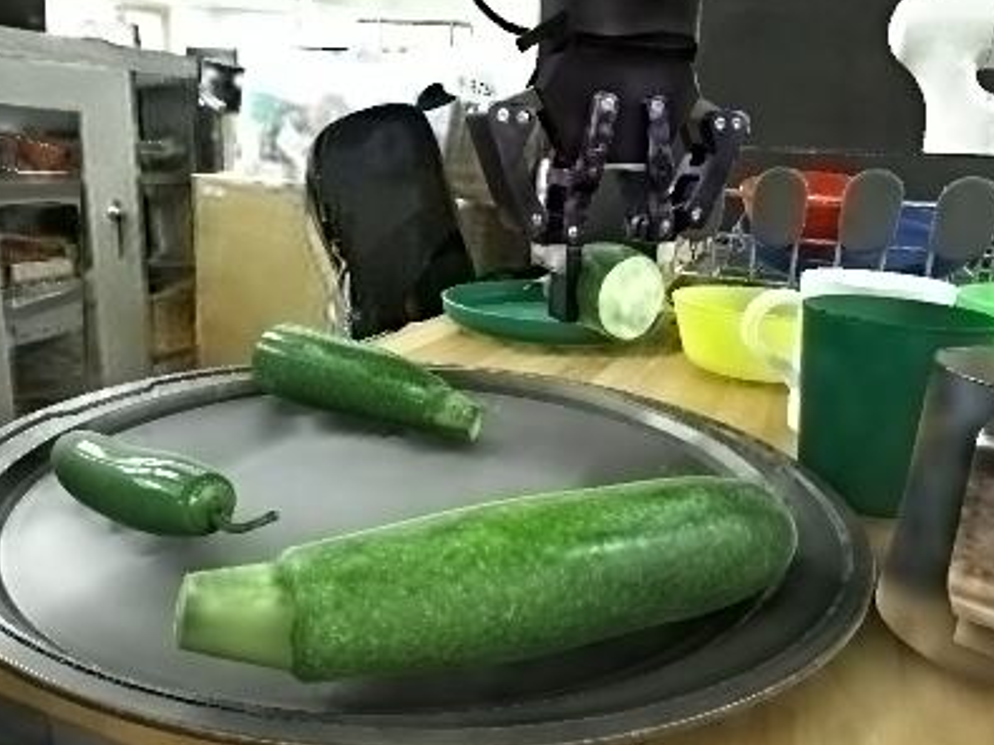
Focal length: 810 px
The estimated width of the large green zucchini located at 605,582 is 42mm.
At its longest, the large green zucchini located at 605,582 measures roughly 176mm.
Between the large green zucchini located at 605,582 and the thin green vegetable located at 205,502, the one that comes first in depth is the large green zucchini.
